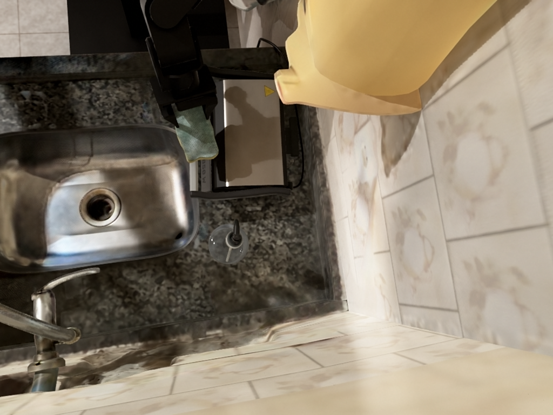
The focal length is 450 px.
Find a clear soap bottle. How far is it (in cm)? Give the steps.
Pixel: (227, 236)
Edges: (219, 226), (237, 262)
Size in pixels = √((237 − 219)² + (262 − 226)²) = 40 px
Physical size ≈ 7.3 cm
Distance from the camera = focal length × physical size / size in pixels = 450 × 7.3 / 40 = 82.1 cm
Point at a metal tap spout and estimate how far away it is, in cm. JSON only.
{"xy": [37, 327], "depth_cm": 57.1}
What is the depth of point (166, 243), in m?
1.096
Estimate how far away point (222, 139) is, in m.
0.926
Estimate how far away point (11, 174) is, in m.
1.056
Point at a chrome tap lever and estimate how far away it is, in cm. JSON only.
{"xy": [53, 282], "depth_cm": 69.4}
